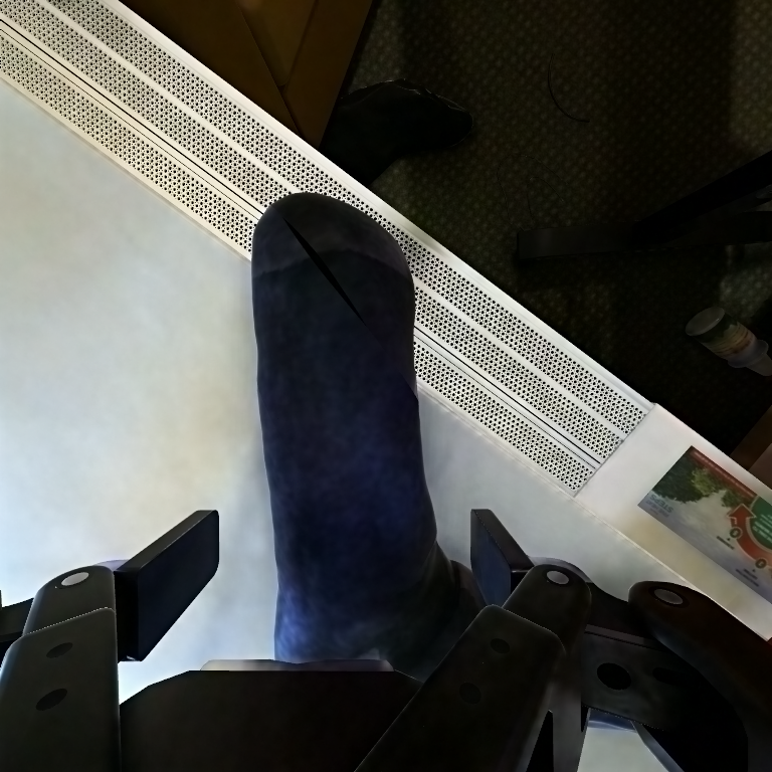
Query: Is 4.8 cm more than the distance from the fingertips to point (191, 295)? Reply YES or NO.
Result: NO
Query: Is 20 cm more than the distance from the fingertips to point (109, 454)? Reply YES or NO.
Result: YES
Query: Is 20 cm more than the distance from the fingertips to point (104, 225)? Reply YES or NO.
Result: YES
